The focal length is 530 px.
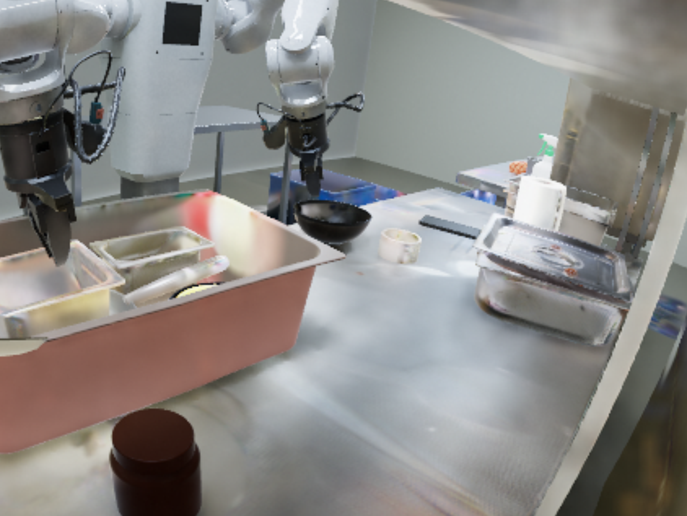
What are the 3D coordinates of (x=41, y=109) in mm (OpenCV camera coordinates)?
(-268, -139, 410)

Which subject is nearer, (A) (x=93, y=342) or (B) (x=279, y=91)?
(A) (x=93, y=342)

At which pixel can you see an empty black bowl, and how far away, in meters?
[332,217], 1.244 meters

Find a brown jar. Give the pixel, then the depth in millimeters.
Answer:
(173, 464), 396 millimeters

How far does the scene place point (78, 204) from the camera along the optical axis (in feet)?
6.805

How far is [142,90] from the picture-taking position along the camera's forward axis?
3.008ft

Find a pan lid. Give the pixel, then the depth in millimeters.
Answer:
[533,254], 998 millimeters

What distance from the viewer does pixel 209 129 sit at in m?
2.536

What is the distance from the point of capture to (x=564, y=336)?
2.921ft

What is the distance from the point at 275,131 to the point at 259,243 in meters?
0.217

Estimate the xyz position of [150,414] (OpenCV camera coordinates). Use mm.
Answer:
(-174, 139, 440)

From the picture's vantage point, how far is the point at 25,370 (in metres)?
0.428

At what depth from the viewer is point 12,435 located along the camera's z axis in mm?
443

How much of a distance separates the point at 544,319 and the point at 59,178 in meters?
0.787

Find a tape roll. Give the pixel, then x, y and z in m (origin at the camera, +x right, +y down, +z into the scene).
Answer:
(399, 253), at (0.118, -0.011, 1.115)

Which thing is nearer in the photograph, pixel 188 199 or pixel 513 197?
pixel 188 199

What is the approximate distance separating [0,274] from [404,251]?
77.5 cm

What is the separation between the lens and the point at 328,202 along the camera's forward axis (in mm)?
1244

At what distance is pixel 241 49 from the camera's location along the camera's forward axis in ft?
3.657

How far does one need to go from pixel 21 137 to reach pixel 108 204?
0.387 meters
